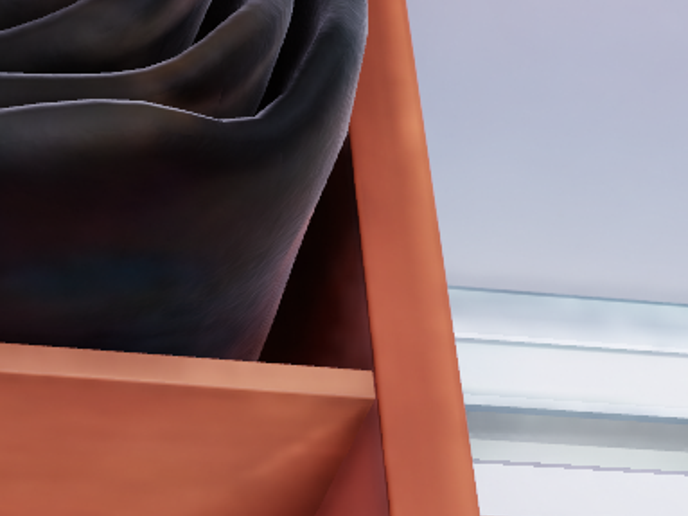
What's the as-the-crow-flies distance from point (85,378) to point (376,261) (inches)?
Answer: ~1.1 inches
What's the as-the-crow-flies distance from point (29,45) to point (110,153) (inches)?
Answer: ~0.6 inches
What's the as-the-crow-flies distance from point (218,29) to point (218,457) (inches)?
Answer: ~1.5 inches
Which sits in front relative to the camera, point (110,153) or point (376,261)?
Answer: point (110,153)
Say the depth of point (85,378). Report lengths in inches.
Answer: ~5.3 inches
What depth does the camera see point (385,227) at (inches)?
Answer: ~5.9 inches
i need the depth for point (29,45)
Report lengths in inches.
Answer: ~5.2 inches
